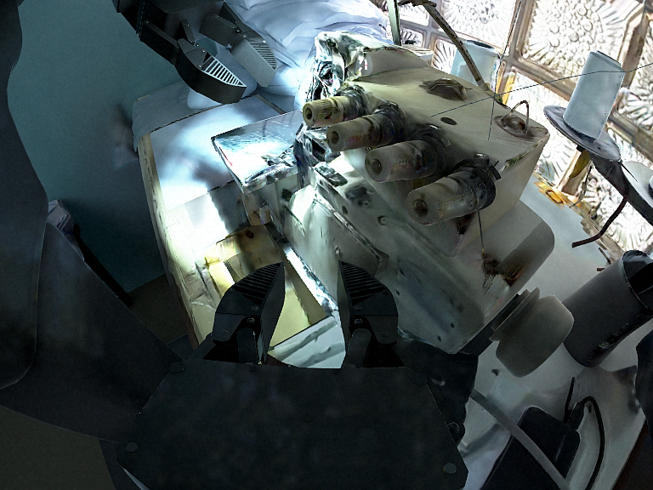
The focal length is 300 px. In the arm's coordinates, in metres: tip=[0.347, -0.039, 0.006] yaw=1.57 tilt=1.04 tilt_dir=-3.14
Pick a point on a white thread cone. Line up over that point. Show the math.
White thread cone: at (585, 118)
Where the gripper would land: (314, 326)
Gap right in the picture ≈ 0.307 m
Gap up in the picture ≈ 0.158 m
Picture right, in the arm's axes = (cos(yaw), sin(yaw)) = (cos(1.57), sin(1.57)) = (0.001, 1.000)
Picture up, in the arm's axes = (-sin(yaw), cos(yaw)) = (-1.000, 0.001)
Move = gap right × picture right + gap up × picture up = 0.307 × (0.001, 1.000) + 0.158 × (-1.000, 0.001) = (-0.158, 0.307) m
Target = tip + move = (0.347, -0.039) + (-0.158, 0.307) = (0.189, 0.268) m
Distance to move = √((-0.158)² + 0.307²) = 0.345 m
Lined up before the move (within 0.02 m)? 0.345 ≥ 0.02, so no
